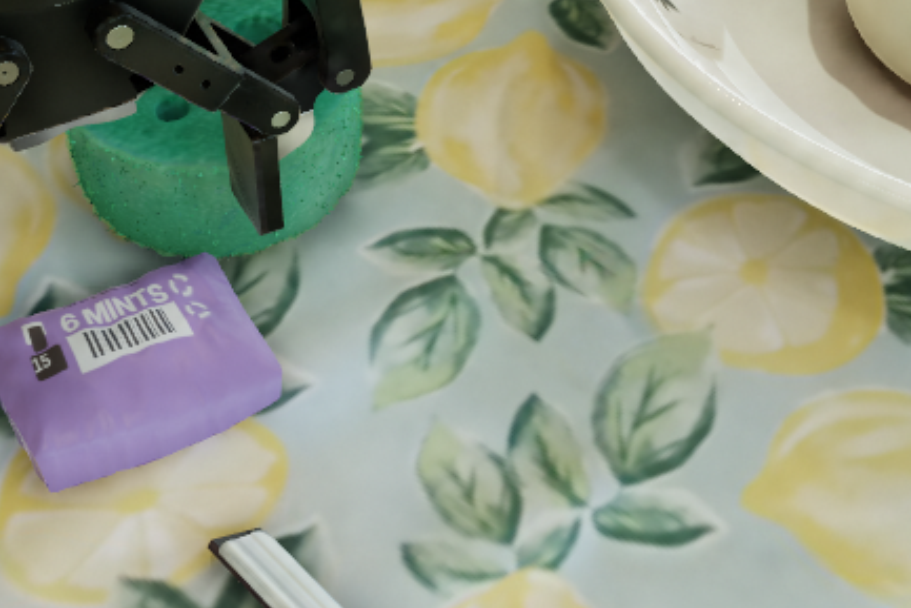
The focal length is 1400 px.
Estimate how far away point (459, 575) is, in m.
0.371
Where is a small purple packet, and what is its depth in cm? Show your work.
Location: (133, 354)
Opposite edges: (8, 417), (256, 329)
Apparent size = √((256 − 8)² + (417 − 329)²) = 263 px
Physical size ≈ 7.4 cm
Distance = focal length × physical size ÷ apparent size = 1400 × 7.4 ÷ 263 = 39.4 cm
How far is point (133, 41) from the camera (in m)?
0.307
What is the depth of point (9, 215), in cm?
45.3
